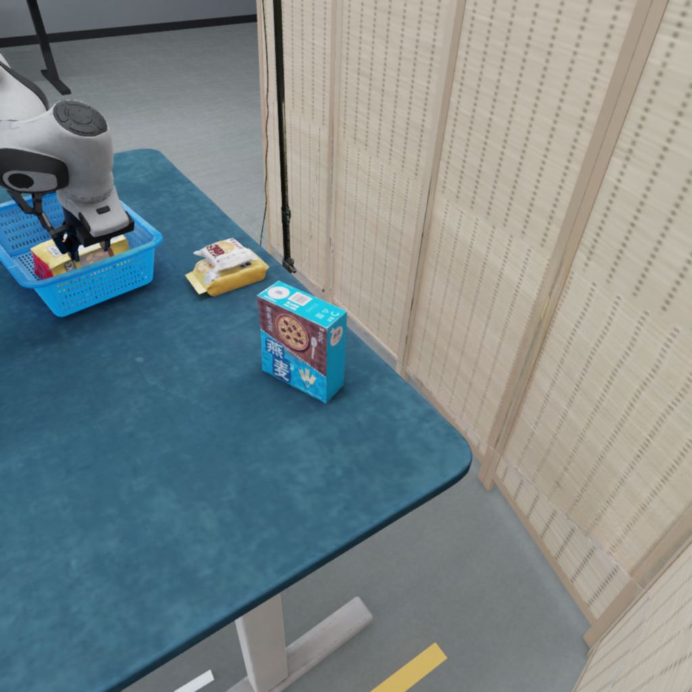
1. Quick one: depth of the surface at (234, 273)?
43.3 in
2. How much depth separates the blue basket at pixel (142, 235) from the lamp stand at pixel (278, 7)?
11.7 in
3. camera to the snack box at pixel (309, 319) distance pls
31.5 in
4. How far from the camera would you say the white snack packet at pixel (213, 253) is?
43.1 in
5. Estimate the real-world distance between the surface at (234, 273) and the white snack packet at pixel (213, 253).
2.2 in
